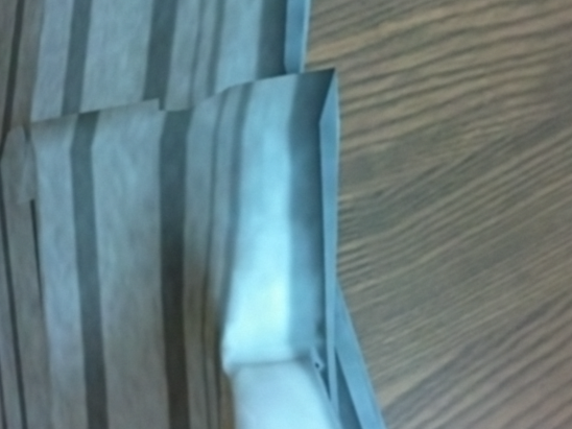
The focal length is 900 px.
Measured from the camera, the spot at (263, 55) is 110 mm away.
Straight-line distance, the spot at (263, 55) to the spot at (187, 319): 34 mm.
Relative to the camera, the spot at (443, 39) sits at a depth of 427 mm.
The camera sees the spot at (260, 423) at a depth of 89 mm.
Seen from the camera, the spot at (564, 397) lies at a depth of 473 mm.
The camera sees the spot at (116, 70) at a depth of 139 mm.
